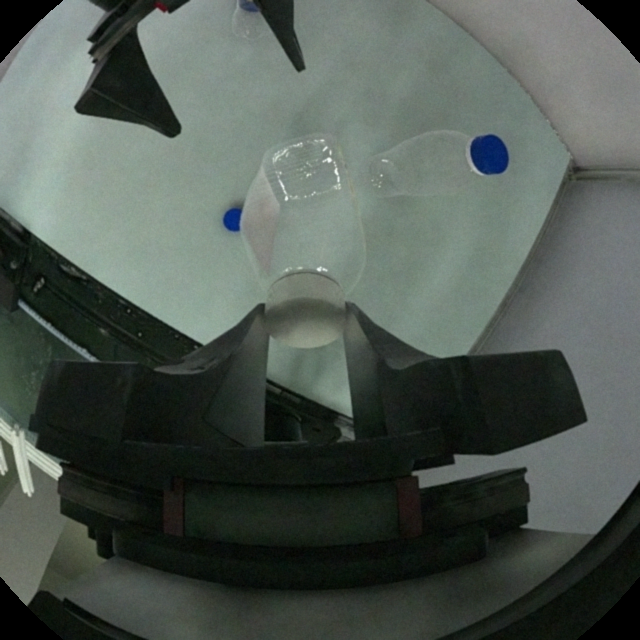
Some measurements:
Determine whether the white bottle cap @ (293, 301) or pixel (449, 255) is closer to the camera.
Looking at the white bottle cap @ (293, 301) and pixel (449, 255), the camera sits closer to the white bottle cap @ (293, 301).

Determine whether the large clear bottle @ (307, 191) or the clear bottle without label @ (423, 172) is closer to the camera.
Looking at the large clear bottle @ (307, 191) and the clear bottle without label @ (423, 172), the camera sits closer to the large clear bottle.

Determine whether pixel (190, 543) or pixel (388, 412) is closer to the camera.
Looking at pixel (190, 543) and pixel (388, 412), the camera sits closer to pixel (190, 543).

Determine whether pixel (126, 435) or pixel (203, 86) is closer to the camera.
Looking at pixel (126, 435) and pixel (203, 86), the camera sits closer to pixel (126, 435).

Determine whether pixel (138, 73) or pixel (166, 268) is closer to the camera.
Looking at pixel (138, 73) and pixel (166, 268), the camera sits closer to pixel (138, 73).

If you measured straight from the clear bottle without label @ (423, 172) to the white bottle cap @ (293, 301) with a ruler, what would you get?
The Euclidean distance from the clear bottle without label @ (423, 172) to the white bottle cap @ (293, 301) measures 17.2 cm.

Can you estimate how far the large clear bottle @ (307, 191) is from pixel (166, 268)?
Straight-line distance, pixel (166, 268) to the large clear bottle @ (307, 191): 27.2 cm.

